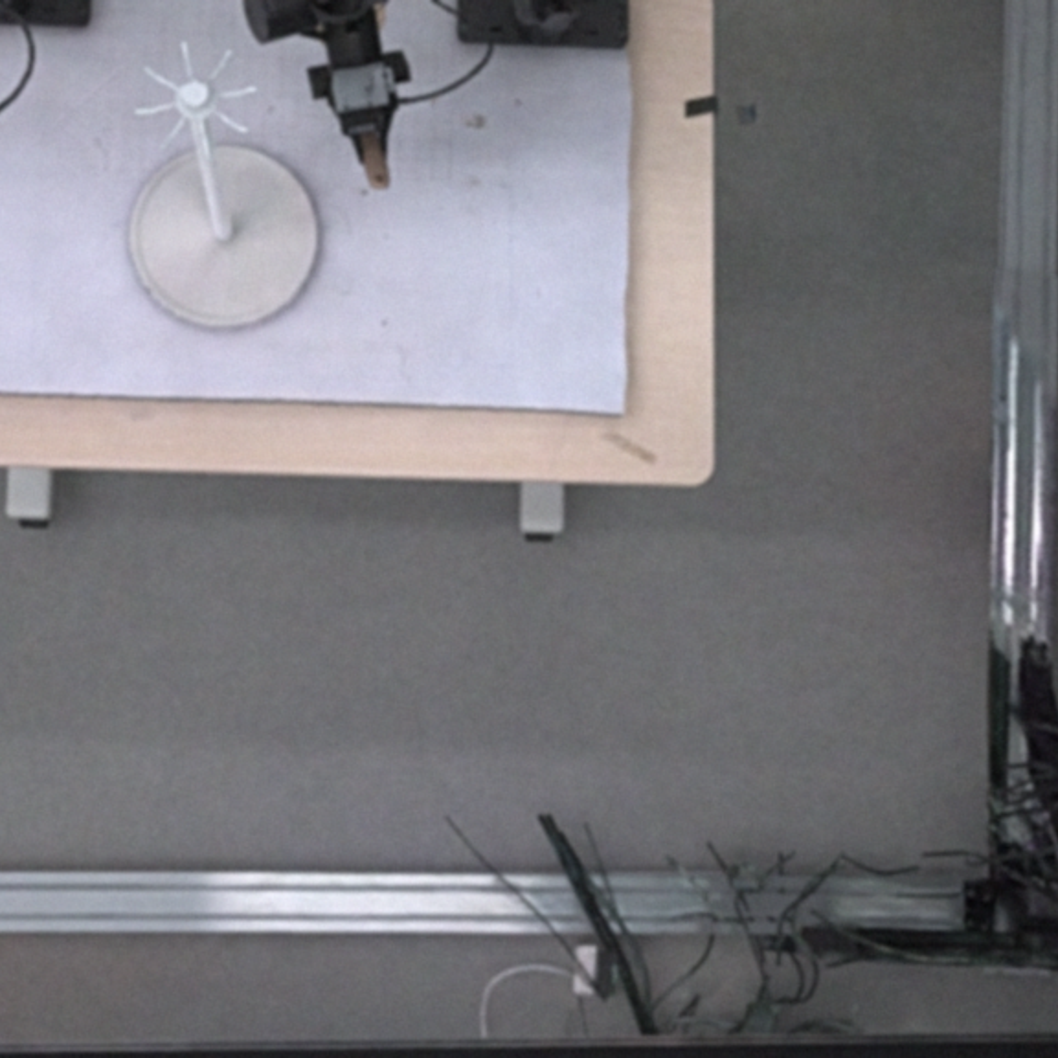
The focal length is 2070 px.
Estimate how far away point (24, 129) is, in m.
2.356
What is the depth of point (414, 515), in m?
2.959
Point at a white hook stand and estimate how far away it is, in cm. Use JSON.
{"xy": [206, 215], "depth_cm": 233.9}
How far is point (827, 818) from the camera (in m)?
2.923
